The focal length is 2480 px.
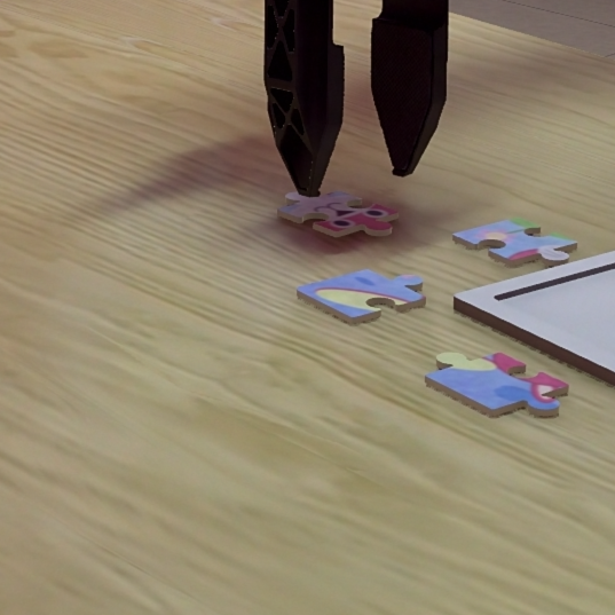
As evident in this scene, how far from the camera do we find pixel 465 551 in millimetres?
631

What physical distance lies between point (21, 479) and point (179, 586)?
0.243ft

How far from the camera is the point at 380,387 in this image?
2.382 ft

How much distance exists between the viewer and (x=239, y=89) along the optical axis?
3.283ft

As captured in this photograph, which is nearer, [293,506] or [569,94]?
[293,506]

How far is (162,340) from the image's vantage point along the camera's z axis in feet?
2.480

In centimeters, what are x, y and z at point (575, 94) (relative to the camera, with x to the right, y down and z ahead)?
(10.8, -8.6, 100.4)

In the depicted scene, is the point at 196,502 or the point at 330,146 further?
the point at 330,146

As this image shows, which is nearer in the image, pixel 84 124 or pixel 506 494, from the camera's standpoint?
pixel 506 494

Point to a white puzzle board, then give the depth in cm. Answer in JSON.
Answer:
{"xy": [604, 314], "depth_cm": 77.5}

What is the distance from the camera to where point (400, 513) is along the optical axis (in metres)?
0.650

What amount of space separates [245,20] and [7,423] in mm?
436

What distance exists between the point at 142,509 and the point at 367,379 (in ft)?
0.350

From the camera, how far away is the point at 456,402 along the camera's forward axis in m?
0.717

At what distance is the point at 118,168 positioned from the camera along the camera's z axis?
906 mm

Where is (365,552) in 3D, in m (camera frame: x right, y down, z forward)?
(0.015, 0.062, 0.629)

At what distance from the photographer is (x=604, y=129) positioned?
37.81 inches

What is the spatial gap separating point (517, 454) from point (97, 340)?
0.143m
